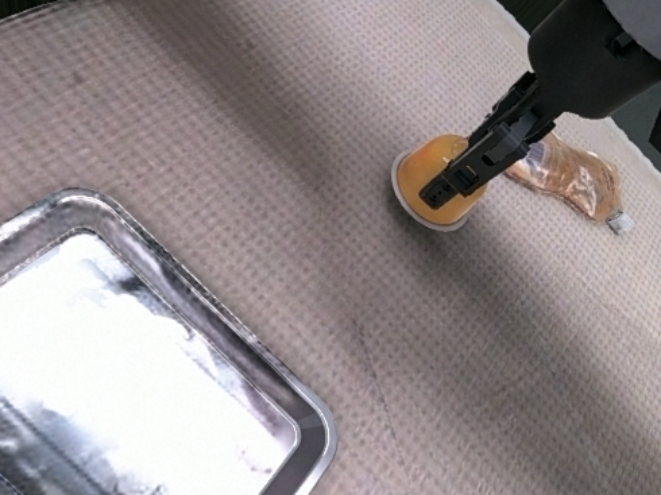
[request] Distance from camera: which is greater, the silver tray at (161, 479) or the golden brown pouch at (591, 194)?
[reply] The golden brown pouch.
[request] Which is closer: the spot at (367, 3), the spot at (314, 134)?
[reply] The spot at (314, 134).
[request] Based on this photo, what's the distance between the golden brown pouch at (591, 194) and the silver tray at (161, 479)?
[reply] 54.8 cm.
